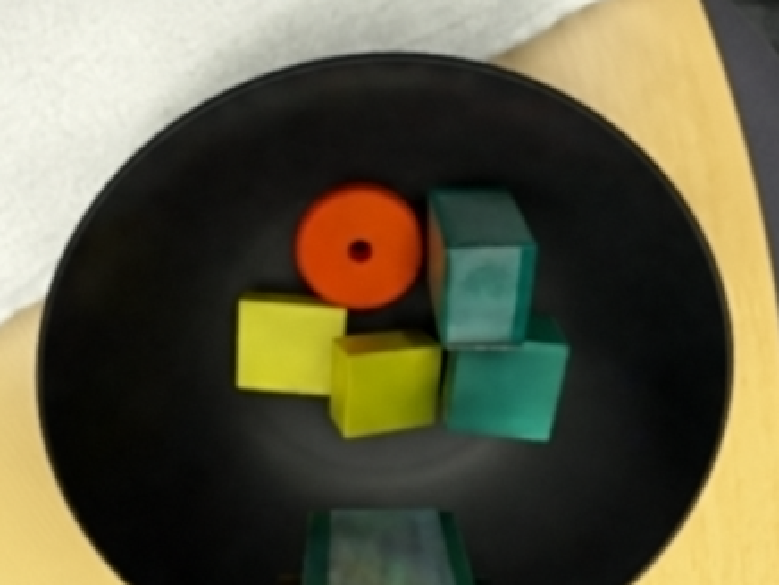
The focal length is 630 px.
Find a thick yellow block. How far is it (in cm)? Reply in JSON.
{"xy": [381, 394], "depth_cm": 18.3}
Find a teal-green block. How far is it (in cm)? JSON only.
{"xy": [472, 305], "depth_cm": 15.6}
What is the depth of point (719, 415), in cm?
13.9
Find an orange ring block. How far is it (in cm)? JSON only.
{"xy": [329, 235], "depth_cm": 17.5}
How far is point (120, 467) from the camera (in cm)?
17.3
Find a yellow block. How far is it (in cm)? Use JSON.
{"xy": [297, 358], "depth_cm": 19.2}
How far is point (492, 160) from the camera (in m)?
0.166
